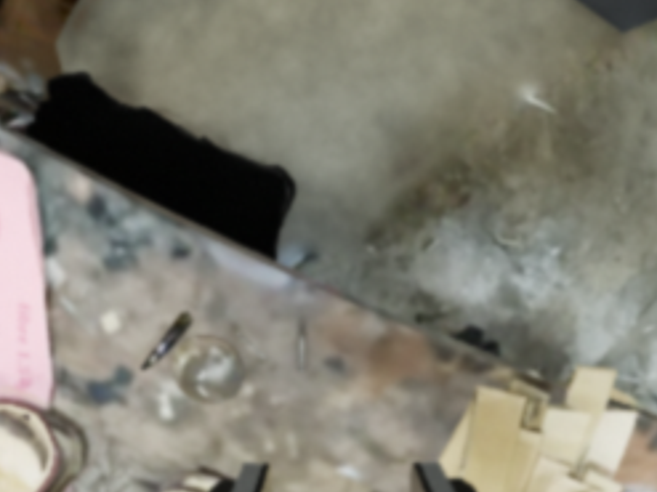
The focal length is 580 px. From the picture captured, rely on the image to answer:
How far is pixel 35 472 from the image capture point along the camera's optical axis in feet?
0.834

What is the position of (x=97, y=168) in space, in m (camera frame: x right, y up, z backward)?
(-0.260, 0.081, -0.615)

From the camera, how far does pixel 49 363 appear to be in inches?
11.55

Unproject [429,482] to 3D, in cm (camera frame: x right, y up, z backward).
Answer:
(2.3, -5.6, -12.8)

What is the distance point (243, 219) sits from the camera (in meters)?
0.616

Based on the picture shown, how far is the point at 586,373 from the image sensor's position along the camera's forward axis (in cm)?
26.0

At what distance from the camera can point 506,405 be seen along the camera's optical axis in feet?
0.811

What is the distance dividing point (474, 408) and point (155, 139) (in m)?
0.475

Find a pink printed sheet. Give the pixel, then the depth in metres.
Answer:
(6,333), 0.290 metres

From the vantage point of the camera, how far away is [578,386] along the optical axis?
26.1cm

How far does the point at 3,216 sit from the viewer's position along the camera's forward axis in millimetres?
278

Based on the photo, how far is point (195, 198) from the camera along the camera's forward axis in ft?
1.975

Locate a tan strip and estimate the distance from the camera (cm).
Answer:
[488, 453], 25.2 cm
